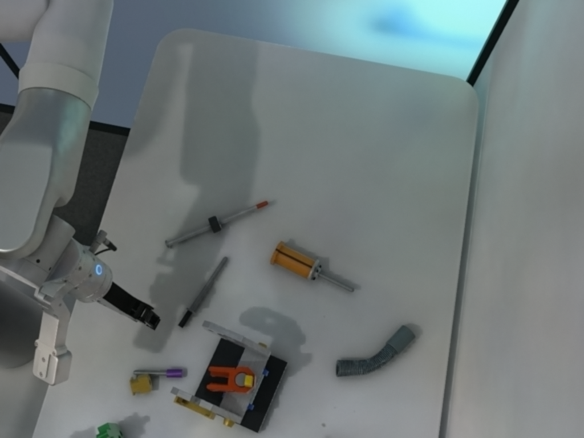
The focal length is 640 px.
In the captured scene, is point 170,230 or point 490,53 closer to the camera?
point 170,230

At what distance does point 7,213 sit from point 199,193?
17.20 inches

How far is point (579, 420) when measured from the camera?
0.538 m

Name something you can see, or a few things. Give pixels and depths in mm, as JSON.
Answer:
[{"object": "dark grey ribbed pipe", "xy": [345, 368], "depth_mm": 970}, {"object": "slider", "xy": [143, 383], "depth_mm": 961}, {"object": "orange cylinder", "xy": [283, 252], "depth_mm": 1015}, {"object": "bar", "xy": [188, 315], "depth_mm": 1005}, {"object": "yoke", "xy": [228, 371], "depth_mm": 872}]

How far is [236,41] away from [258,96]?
4.82 inches

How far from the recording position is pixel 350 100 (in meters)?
1.145

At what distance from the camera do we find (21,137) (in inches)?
27.74

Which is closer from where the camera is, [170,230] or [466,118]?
[170,230]

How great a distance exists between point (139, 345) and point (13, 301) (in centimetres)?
43.3

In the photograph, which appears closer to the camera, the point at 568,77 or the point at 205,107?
the point at 568,77

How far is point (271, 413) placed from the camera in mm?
970

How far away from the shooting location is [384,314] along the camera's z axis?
1.021 meters

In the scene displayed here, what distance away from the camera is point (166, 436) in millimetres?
959

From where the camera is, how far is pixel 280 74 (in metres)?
1.161

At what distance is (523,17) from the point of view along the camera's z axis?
1.010 meters

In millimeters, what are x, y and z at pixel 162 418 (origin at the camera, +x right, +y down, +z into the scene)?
(-197, 302, 967)

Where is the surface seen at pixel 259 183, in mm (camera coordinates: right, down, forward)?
(-56, -61, 1092)

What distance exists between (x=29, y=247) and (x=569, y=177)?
0.573m
